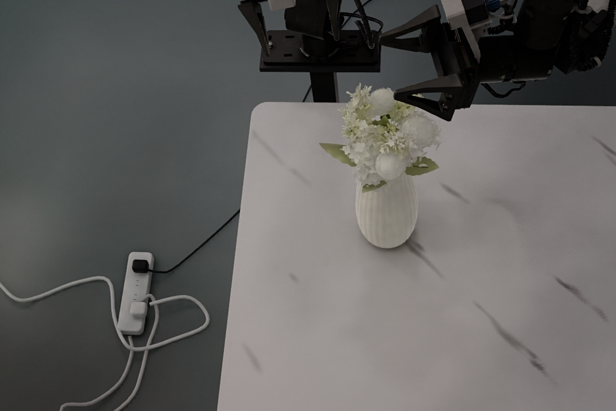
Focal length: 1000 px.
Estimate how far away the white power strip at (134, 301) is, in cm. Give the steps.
Real size ≈ 20.5 cm
Edge pixels: (129, 334), (143, 252)
Size in the image = √((143 − 129)² + (334 − 252)²) = 83 px
Distance = focal length × real size ÷ size in the image = 1000 × 20.5 ÷ 83 = 247.0 cm
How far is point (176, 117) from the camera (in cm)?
261.8
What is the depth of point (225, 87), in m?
2.65
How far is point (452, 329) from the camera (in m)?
1.49
